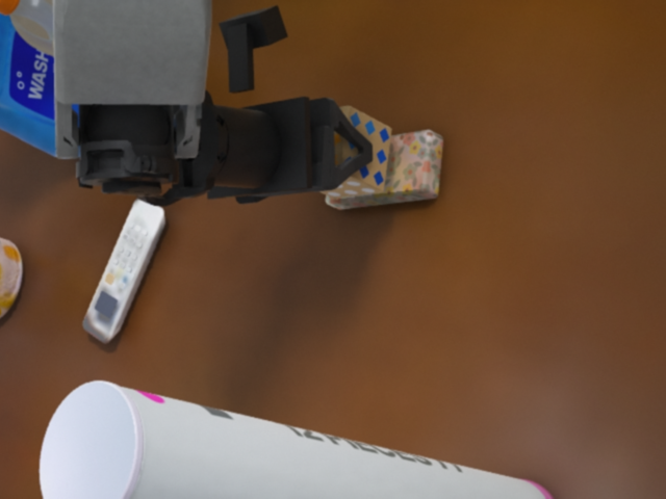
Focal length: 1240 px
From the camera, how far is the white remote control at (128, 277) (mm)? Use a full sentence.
The range from the camera to the white remote control at (128, 277) is 1206 millimeters.

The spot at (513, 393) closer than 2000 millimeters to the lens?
Yes.

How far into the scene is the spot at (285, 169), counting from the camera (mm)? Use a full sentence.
The spot at (285, 169) is at a depth of 894 millimeters.

